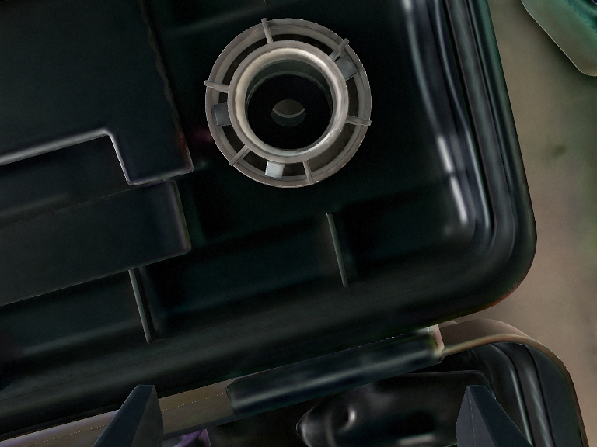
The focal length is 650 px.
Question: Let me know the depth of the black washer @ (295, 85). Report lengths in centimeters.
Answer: The camera is 18.4 cm from the black washer @ (295, 85).

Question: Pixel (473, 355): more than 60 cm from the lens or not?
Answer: no

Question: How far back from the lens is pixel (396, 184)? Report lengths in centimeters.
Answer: 20.7 cm from the camera.

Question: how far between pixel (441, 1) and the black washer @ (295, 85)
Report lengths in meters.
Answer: My estimate is 0.049 m.

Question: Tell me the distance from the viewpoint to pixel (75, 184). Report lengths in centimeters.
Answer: Roughly 20.5 cm from the viewpoint.

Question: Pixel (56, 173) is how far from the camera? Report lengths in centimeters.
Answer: 20.5 cm, roughly.

